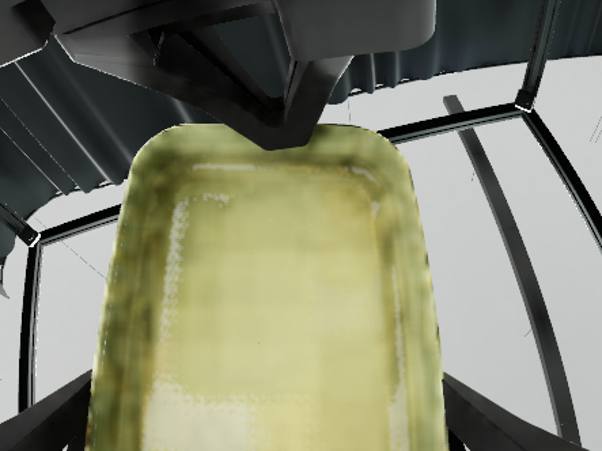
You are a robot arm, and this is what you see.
Query: distance camera pixel <329, 410>
(Unit: centimetres) Reply in plain English.
Result: The distance between the lens and pixel <329, 410> is 11.1 centimeters.
Query: Pixel <173, 121> is how far from the drip tray near <234, 417> (centimetres)? Reply in plain English.
Result: The drip tray near <234, 417> and pixel <173, 121> are 172.3 centimeters apart.
Query: Quick sanity check: pixel <453, 21> more than 200 centimeters out from the camera?
Result: Nope.
Query: How far away does the drip tray near <234, 417> sit from the point where this was shot (centimetres)? Reply in plain English.
Result: The drip tray near <234, 417> has a depth from the camera of 10.8 centimeters.
Query: I'm trying to tell which is farther from the camera, pixel <173, 121> or pixel <203, 290>. Reply in plain English.
Result: Checking pixel <173, 121> against pixel <203, 290>, the farther from the camera turns out to be pixel <173, 121>.
